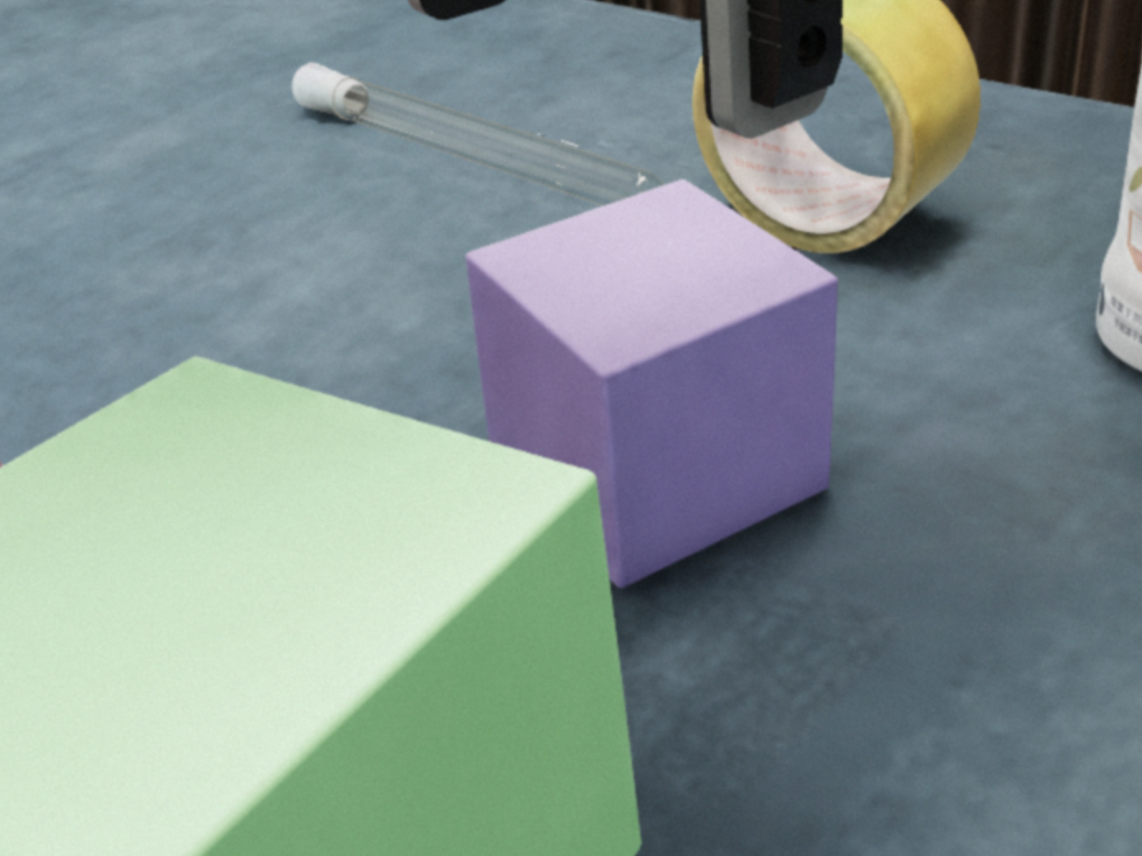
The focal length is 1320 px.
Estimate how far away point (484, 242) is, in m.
0.50
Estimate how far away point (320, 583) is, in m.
0.14
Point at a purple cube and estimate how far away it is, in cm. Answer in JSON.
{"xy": [718, 364], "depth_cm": 32.0}
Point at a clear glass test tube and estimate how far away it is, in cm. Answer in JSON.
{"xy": [555, 162], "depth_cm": 51.7}
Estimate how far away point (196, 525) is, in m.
0.15
